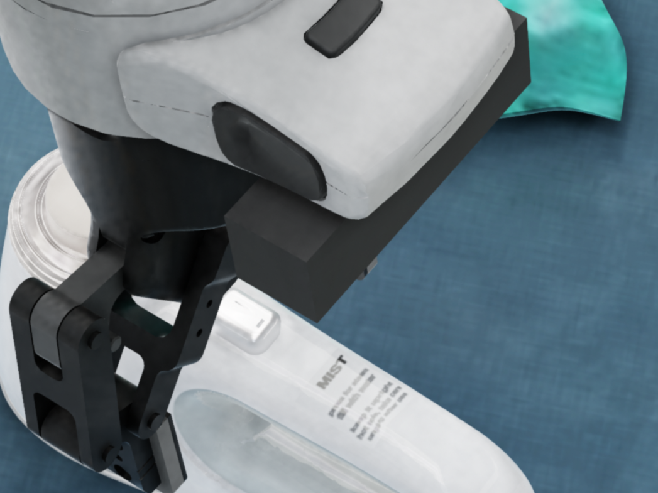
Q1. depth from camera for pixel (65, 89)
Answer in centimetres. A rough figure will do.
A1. 69 centimetres

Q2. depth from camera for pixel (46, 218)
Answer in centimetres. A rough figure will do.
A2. 86 centimetres

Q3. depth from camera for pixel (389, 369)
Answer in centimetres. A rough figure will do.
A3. 95 centimetres

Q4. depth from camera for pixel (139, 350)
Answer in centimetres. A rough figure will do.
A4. 79 centimetres

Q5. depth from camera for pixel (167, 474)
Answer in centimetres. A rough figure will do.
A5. 82 centimetres

